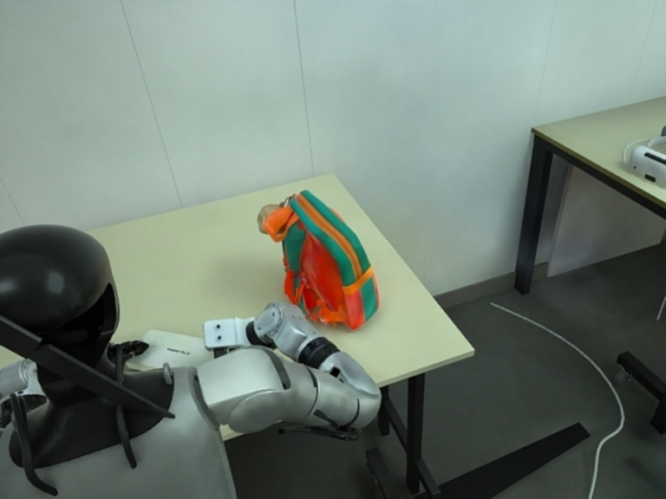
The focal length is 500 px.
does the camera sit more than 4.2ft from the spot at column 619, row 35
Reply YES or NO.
YES
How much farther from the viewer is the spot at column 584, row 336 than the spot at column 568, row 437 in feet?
1.1
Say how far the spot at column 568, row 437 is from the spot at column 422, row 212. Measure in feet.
2.8
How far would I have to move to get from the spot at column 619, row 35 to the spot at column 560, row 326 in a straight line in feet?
3.5
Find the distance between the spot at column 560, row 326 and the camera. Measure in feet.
6.4
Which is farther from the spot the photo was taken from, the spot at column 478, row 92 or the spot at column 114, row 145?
spot at column 478, row 92
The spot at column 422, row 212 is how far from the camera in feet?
5.8
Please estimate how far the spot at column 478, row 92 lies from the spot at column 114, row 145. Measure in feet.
3.6
